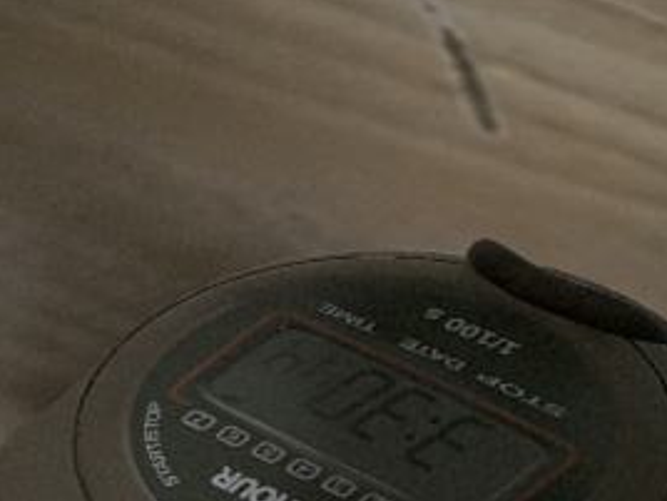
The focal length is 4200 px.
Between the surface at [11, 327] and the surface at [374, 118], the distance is 5.4 cm.
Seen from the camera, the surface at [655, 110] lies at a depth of 46.2 cm.
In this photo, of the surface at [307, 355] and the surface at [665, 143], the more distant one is the surface at [665, 143].
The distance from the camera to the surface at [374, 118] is 46.2 cm.
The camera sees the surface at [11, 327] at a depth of 43.0 cm.
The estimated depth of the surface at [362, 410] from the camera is 38.7 cm.
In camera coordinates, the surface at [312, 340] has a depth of 39.6 cm.
